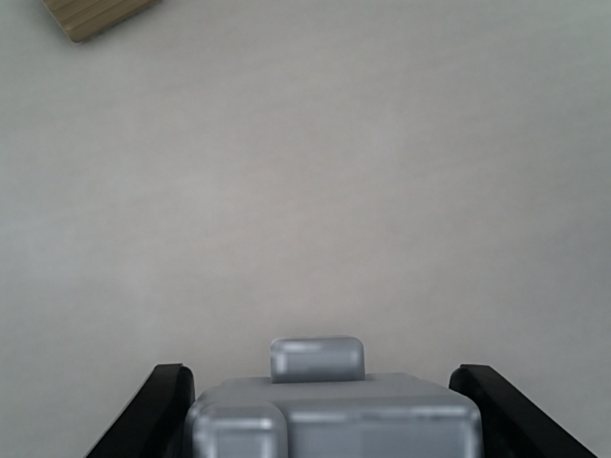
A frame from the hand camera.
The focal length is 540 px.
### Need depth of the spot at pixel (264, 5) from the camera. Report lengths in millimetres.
168 millimetres

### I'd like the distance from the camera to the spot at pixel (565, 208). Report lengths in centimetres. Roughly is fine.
16 centimetres

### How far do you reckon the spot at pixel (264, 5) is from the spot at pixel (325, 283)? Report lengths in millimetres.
87 millimetres

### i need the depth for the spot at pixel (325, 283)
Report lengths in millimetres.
157 millimetres

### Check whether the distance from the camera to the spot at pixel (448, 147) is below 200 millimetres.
Yes

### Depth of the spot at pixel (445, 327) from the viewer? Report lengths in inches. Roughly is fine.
6 inches

